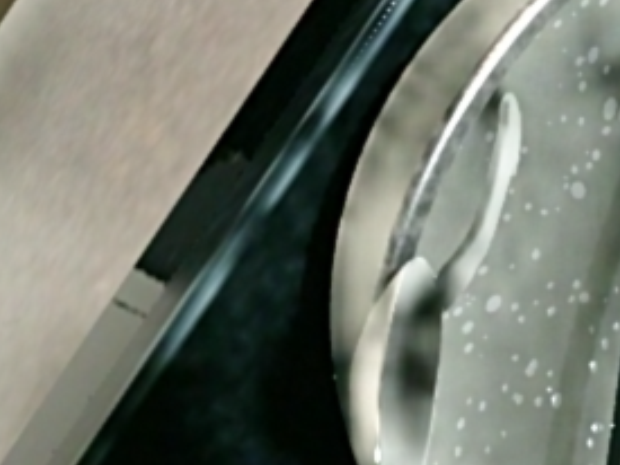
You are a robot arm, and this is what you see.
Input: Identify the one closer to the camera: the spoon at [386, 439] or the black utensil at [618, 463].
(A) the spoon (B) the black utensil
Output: A
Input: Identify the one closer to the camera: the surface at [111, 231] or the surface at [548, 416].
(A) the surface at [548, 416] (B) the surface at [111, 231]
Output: A
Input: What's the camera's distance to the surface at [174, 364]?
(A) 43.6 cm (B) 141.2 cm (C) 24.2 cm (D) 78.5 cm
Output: C
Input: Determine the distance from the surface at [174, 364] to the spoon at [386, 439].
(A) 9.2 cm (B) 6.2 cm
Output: A
